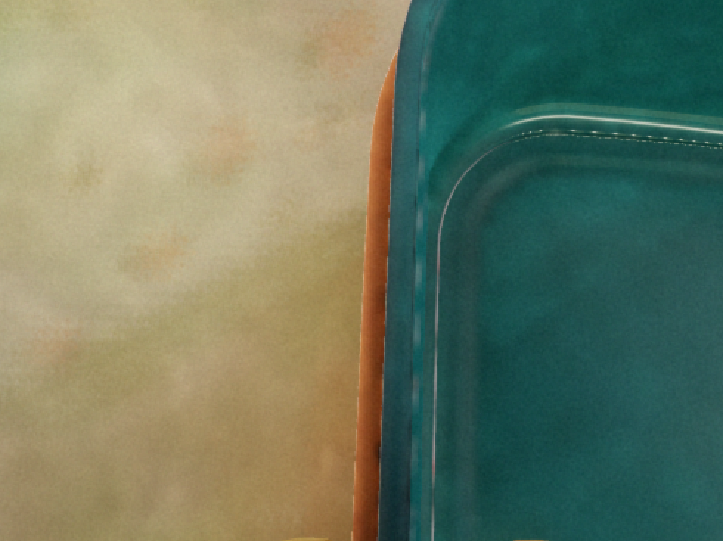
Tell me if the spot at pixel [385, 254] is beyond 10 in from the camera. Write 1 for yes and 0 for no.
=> 0
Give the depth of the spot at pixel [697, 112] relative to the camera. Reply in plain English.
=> About 7.4 in from the camera.
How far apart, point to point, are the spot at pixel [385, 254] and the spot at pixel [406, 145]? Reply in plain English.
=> About 0.9 in, straight-line.
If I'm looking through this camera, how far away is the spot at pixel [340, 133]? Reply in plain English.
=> 8.2 in or so.
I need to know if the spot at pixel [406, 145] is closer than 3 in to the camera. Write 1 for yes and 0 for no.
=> 0
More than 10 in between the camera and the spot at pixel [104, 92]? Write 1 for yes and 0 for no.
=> 0
